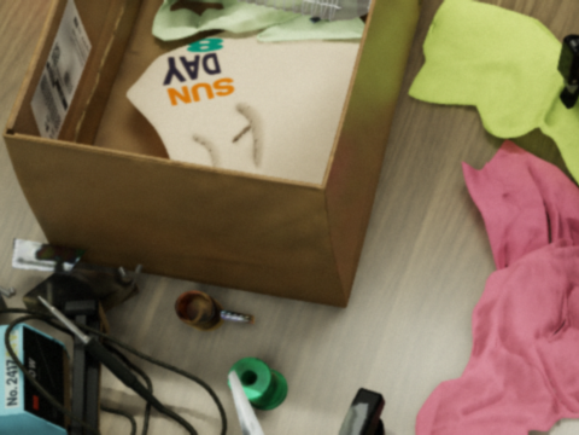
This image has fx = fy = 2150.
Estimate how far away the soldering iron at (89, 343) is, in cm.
240.9
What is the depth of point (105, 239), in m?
2.427
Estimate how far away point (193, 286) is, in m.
2.469
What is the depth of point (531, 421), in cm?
233.6
